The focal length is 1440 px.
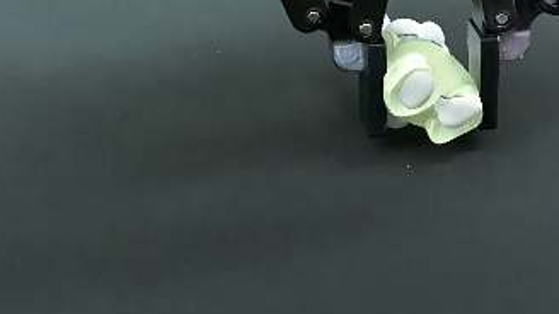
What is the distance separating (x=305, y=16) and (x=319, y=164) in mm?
58

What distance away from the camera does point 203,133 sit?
0.558 metres

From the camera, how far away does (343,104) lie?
0.577 meters

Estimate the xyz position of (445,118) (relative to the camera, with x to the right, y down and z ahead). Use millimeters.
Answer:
(59, -14, 514)

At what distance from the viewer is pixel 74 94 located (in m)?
0.600

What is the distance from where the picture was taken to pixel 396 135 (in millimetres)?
548

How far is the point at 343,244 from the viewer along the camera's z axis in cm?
47.3

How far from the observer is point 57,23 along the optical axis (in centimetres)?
67.9

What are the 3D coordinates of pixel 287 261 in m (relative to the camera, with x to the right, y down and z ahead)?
(0.002, 0.034, 0.464)

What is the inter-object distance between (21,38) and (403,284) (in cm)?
28.0

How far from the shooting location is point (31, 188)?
523 millimetres

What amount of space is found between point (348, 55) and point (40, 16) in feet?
0.727

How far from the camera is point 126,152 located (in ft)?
1.792

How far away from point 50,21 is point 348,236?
0.840 ft

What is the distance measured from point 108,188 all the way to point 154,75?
0.105 m

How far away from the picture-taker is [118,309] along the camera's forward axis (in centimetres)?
44.3

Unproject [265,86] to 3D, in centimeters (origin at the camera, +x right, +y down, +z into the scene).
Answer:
(-0.6, -2.9, 59.8)
